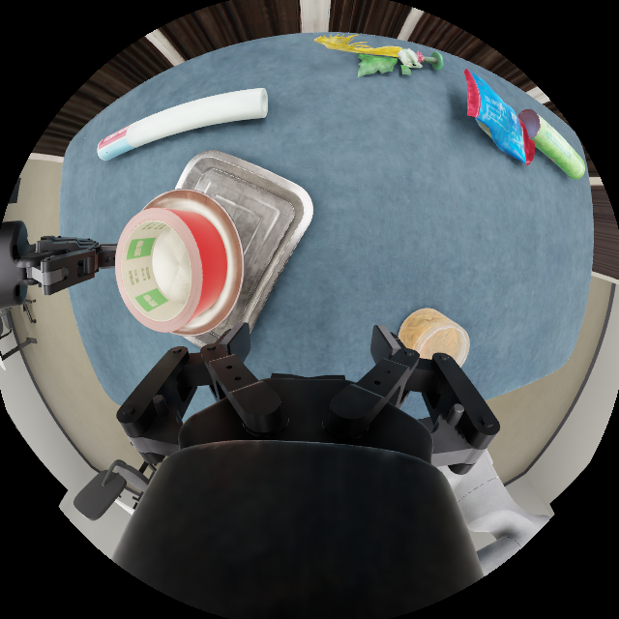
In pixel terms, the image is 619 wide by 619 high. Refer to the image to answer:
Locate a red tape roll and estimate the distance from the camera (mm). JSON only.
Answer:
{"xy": [133, 281], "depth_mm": 155}

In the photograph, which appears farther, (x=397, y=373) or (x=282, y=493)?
(x=397, y=373)

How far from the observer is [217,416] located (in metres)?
0.062

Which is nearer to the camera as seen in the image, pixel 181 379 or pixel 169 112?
pixel 181 379

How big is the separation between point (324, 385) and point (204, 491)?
0.066 metres

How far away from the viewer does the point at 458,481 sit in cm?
29.5

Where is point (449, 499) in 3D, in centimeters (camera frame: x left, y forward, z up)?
(-2.3, 2.1, -3.1)

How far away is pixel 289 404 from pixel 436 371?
0.070 m

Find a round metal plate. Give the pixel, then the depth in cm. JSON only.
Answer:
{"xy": [209, 324], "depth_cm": 19.4}

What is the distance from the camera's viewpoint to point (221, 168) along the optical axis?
0.229 meters

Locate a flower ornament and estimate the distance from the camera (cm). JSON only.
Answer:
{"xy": [365, 68], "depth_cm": 17.0}

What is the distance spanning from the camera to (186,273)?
0.605 feet

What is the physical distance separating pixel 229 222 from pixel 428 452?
0.189 m

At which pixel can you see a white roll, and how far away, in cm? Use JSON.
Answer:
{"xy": [154, 131], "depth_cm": 17.9}

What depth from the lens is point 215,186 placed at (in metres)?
0.240

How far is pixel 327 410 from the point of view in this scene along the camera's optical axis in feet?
0.219

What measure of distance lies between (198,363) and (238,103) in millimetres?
283

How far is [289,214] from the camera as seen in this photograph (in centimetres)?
25.2

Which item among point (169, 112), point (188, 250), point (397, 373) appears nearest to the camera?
point (397, 373)

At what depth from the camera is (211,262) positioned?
150mm

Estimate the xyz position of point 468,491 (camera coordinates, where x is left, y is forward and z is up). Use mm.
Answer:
(-330, 256, -378)
